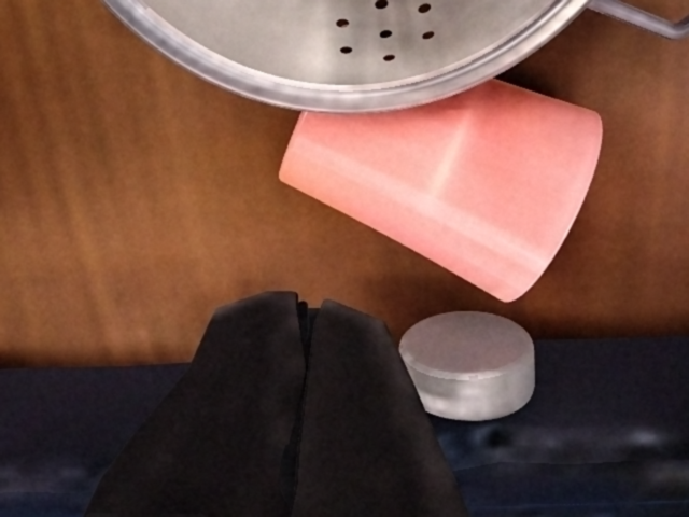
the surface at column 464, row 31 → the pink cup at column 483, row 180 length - 2.5 cm
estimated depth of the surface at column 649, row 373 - 17.8 cm
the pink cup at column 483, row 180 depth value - 13.9 cm
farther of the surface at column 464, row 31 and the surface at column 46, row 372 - the surface at column 46, row 372
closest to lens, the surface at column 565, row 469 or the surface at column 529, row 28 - the surface at column 529, row 28
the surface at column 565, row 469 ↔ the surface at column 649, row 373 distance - 3.5 cm
